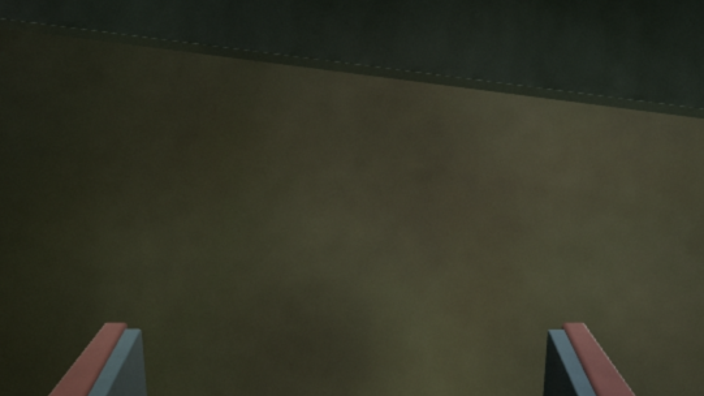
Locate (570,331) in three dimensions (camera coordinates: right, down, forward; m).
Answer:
(0.042, 0.025, 0.172)

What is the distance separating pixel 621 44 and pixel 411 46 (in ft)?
0.738

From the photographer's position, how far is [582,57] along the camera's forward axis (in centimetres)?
97.3

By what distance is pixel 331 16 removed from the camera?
0.993 meters

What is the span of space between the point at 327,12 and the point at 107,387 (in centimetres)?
87.2

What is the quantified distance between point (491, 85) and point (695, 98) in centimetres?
21.5

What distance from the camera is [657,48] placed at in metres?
0.973

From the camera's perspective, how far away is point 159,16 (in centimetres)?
99.9

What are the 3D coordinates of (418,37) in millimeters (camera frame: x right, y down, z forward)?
(72, -174, 984)

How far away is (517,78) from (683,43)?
0.184 m

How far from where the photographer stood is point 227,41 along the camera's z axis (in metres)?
0.990

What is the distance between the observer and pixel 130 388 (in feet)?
0.552

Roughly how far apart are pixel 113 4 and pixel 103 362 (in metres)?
0.902

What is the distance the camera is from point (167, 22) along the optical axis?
99.7cm

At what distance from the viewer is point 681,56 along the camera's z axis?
97.1cm

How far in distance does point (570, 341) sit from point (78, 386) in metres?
0.089

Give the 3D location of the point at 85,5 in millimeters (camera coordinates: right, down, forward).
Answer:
(-293, -211, 1004)

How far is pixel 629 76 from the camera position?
38.07 inches
